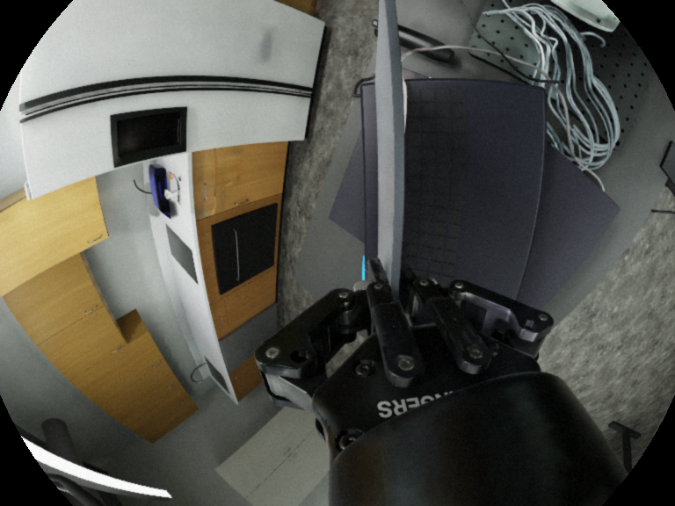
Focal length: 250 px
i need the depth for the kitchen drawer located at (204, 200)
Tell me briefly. I'd estimate 133.2cm.
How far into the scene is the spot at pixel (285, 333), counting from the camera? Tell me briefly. Maybe 9.4cm.
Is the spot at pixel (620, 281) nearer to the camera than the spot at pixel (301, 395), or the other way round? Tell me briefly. The spot at pixel (301, 395) sits closer.
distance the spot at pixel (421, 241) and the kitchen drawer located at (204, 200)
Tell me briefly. approx 137.9cm
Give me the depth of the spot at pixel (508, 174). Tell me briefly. Roughly 24.0cm from the viewpoint.
